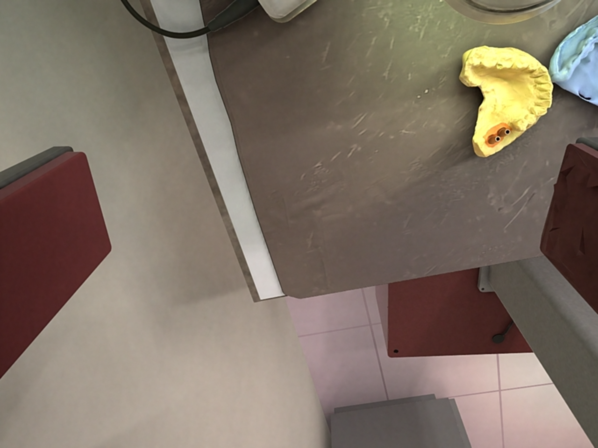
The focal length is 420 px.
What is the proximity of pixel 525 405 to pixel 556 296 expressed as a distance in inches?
44.60

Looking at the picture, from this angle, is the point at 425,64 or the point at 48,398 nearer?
the point at 425,64

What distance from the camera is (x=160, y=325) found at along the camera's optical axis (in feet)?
1.88

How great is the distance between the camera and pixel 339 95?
298mm

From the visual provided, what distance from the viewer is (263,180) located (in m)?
0.33

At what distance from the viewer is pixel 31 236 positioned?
0.203 ft

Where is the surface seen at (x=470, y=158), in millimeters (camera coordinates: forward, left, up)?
(315, -130, 50)

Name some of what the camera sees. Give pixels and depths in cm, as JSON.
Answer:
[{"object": "black power cable", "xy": [126, 5], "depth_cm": 25.6}, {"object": "yellow dental cast", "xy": [508, 109], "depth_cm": 27.9}]

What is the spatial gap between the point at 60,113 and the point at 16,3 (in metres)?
0.11

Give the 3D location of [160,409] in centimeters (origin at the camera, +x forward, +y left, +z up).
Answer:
(53.1, 17.7, -23.8)

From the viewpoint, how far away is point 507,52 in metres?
0.26

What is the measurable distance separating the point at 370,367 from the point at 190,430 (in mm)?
1011

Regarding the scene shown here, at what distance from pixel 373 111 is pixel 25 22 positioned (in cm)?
39.0

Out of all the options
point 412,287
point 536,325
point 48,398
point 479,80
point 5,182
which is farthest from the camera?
point 412,287

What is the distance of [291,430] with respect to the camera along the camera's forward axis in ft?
3.64

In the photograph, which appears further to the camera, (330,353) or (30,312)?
(330,353)

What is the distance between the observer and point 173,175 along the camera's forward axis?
718 mm

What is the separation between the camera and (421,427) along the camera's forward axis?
1410mm
